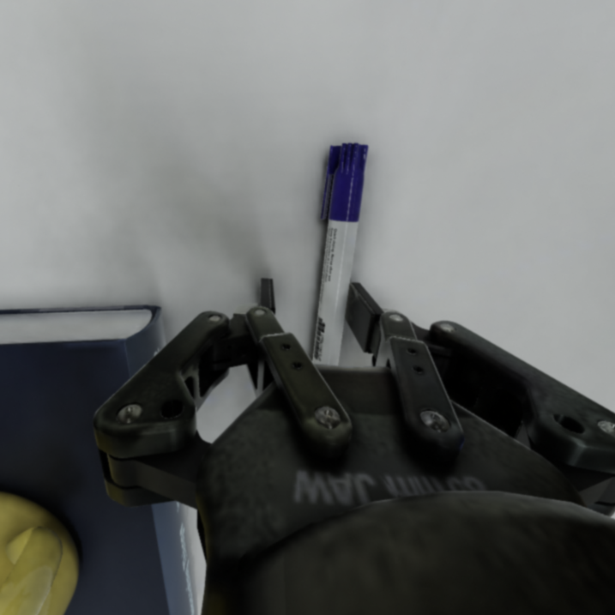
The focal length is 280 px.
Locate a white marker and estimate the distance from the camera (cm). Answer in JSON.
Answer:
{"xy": [336, 310], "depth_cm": 16.0}

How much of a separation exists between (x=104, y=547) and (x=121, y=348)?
118 millimetres

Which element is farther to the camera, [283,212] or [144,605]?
[144,605]

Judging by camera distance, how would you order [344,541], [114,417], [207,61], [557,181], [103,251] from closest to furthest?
[344,541] → [114,417] → [207,61] → [103,251] → [557,181]

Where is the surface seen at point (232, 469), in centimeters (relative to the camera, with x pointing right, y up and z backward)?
(-1.8, -3.3, -6.5)

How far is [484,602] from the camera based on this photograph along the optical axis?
0.03m

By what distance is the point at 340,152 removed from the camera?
0.448 ft

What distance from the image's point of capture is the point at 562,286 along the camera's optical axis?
0.641 ft

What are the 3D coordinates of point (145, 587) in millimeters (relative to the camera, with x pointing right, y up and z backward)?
(-94, -150, -171)

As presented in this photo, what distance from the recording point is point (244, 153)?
134 mm

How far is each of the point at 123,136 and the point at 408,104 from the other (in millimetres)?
150

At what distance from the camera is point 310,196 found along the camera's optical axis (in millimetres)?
149

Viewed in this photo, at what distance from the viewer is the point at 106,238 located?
13.7 cm

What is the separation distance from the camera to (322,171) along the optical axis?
145 millimetres

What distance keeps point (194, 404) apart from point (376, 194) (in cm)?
13.6

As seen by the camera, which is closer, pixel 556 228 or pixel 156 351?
pixel 156 351

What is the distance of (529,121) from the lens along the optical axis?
15.5 centimetres

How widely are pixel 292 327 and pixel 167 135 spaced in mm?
129
